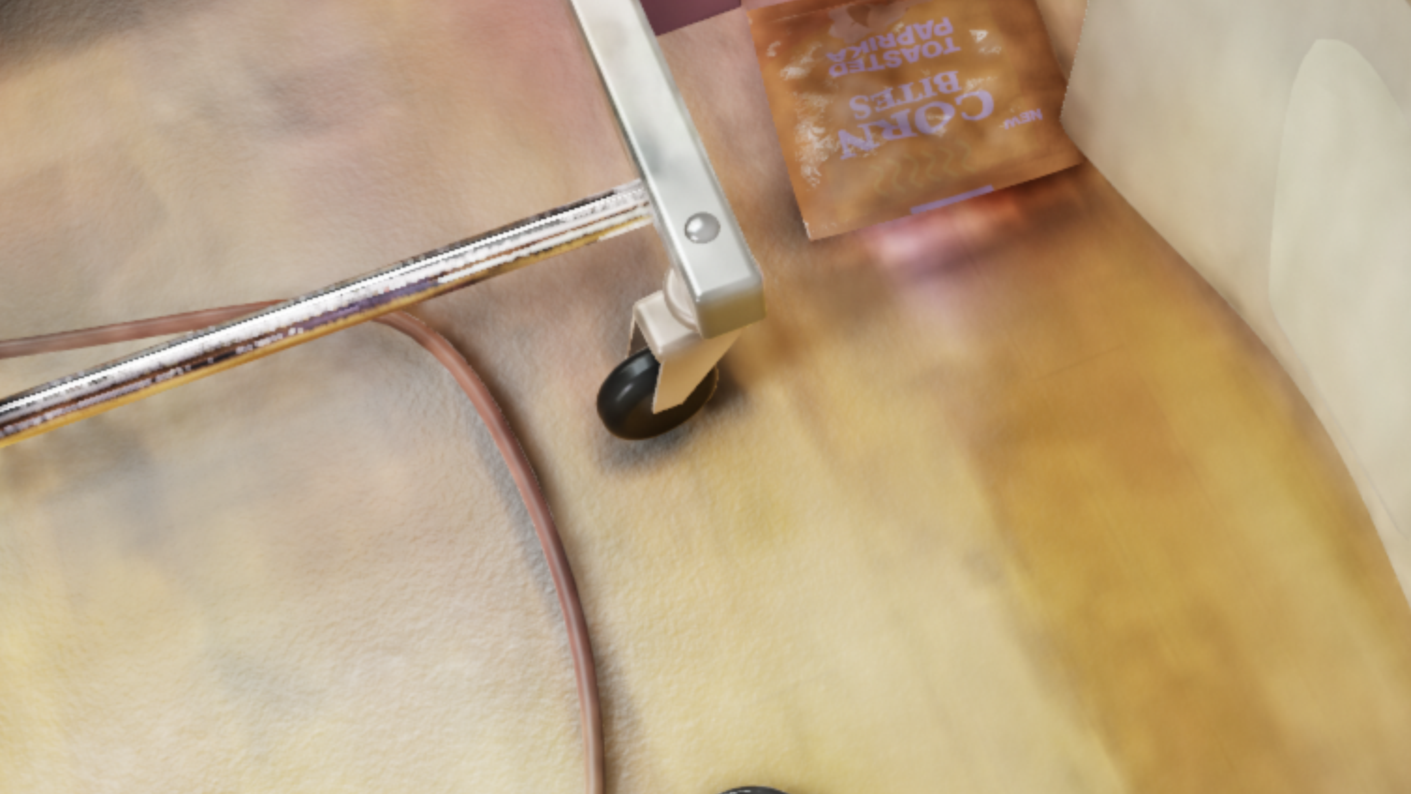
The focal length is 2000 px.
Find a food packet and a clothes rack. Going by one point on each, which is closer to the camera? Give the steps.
Food packet: at (856, 132), depth ≈ 82.8 cm
Clothes rack: at (685, 326), depth ≈ 73.3 cm
Depths: 73.3 < 82.8
Closer to the camera: clothes rack
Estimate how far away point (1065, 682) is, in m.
0.734
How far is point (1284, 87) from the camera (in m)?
0.670
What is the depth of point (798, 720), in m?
0.739
